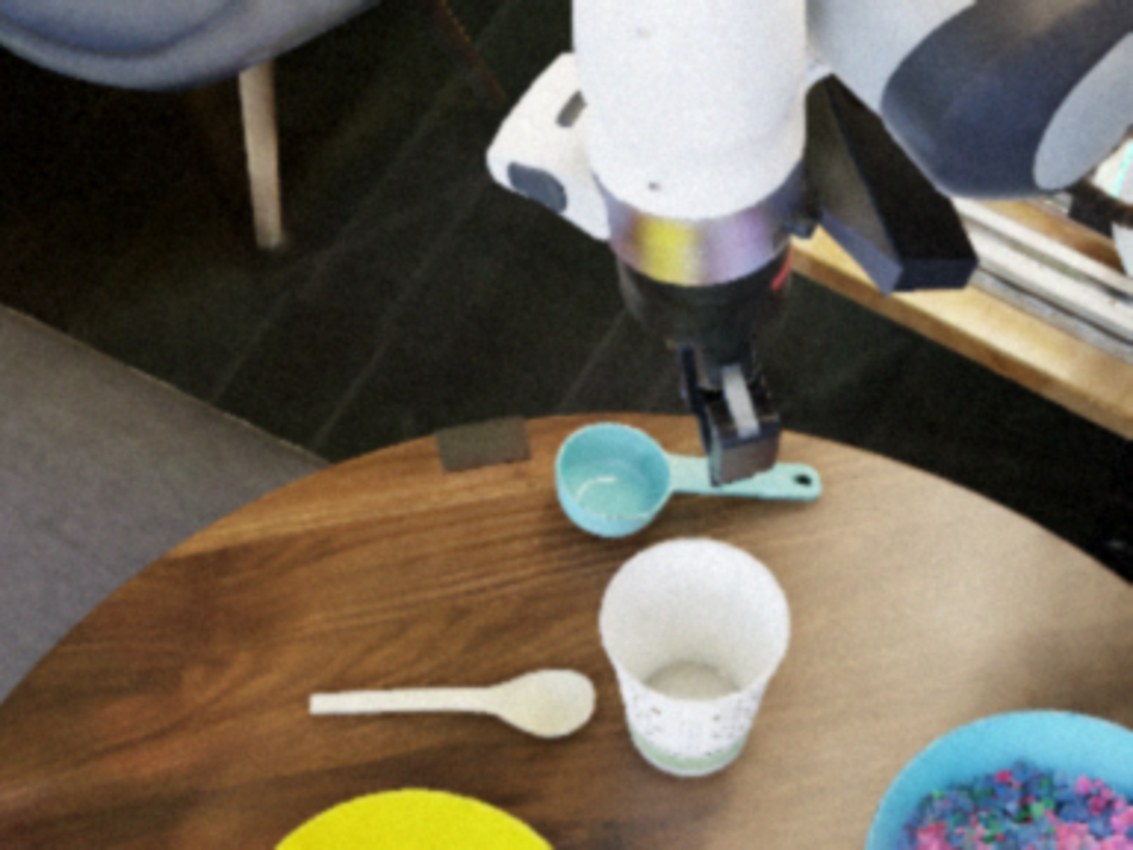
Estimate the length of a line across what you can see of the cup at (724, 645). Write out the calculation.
True span ~ 8.4 cm
Edges: (620, 678), (790, 625)
Apparent span = sqrt((790 - 620)**2 + (678 - 625)**2) = 178 px
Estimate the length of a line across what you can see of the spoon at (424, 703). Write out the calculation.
True span ~ 14.6 cm
Edges: (310, 703), (593, 703)
Apparent span = 593 - 310 = 283 px
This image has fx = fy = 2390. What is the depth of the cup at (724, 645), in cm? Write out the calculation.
Distance from the camera = focal length * true span / apparent span = 2390 * 8.4 / 178 = 112.8 cm
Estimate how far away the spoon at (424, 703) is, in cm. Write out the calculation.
Distance from the camera = focal length * true span / apparent span = 2390 * 14.6 / 283 = 123.3 cm
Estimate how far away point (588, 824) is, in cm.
119.2
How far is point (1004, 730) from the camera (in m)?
1.137
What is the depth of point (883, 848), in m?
1.119
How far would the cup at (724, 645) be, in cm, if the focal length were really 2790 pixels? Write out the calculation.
Distance from the camera = focal length * true span / apparent span = 2790 * 8.4 / 178 = 131.7 cm
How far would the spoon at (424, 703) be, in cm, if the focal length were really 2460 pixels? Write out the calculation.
Distance from the camera = focal length * true span / apparent span = 2460 * 14.6 / 283 = 126.9 cm
